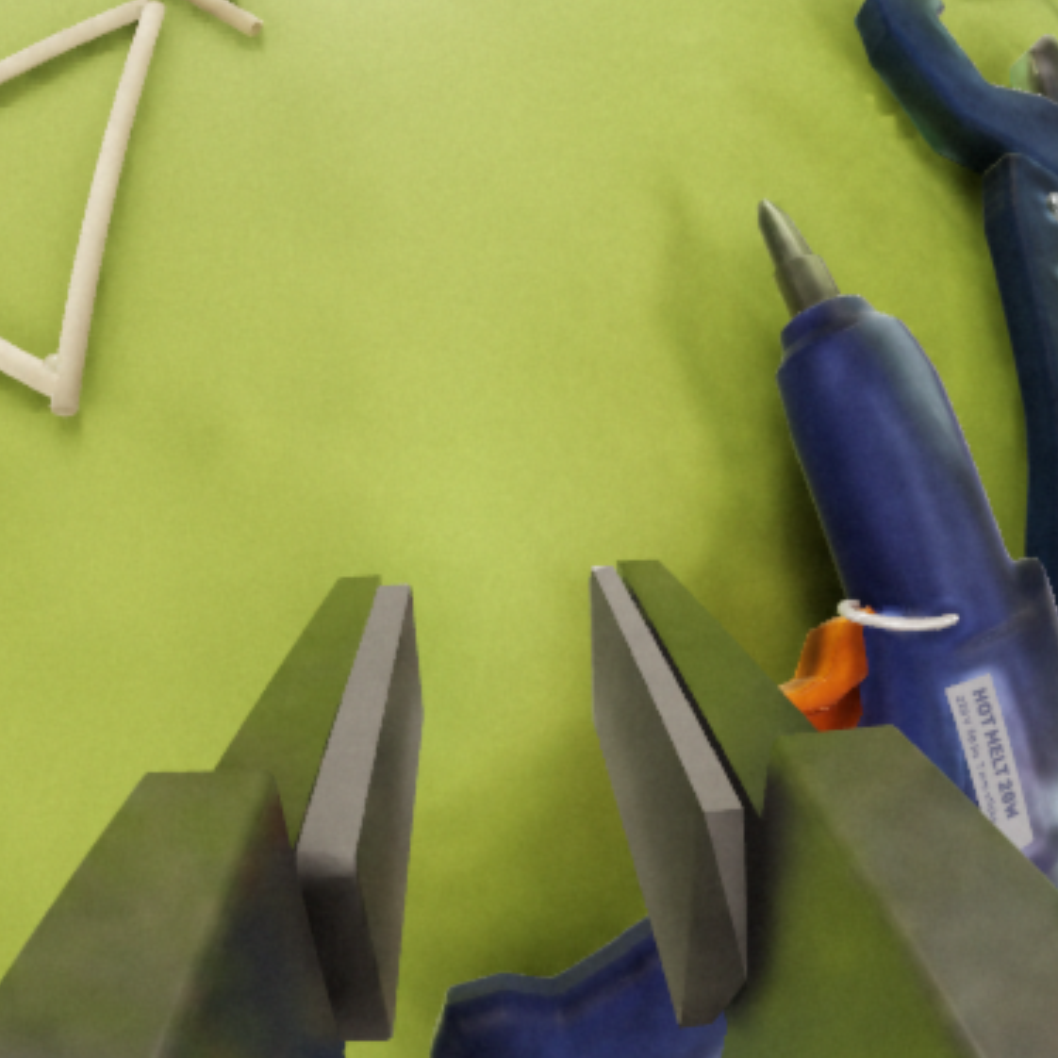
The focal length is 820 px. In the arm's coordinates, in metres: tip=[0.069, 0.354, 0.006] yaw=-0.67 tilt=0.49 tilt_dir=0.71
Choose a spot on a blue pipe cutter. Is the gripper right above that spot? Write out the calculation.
Blue pipe cutter: pixel (1048, 199)
Going straight down, the gripper lands at: (470, 672)
Offset right in the picture ≈ 0.125 m
Offset up in the picture ≈ 0.093 m
Picture right, in the arm's axes = (cos(yaw), sin(yaw)) = (cos(-0.67), sin(-0.67)) = (0.784, -0.621)
Picture up, in the arm's axes = (-sin(yaw), cos(yaw)) = (0.621, 0.784)
Move = offset right · picture right + offset up · picture up = 0.125 · (0.784, -0.621) + 0.093 · (0.621, 0.784) = (0.156, -0.005) m
Goal = tip + move = (0.069, 0.354) + (0.156, -0.005) = (0.225, 0.349) m
Length of the move = √(0.156² + (-0.005)²) = 0.156 m
Lined up (within 0.02 m)? 0.156 ≥ 0.02, so no
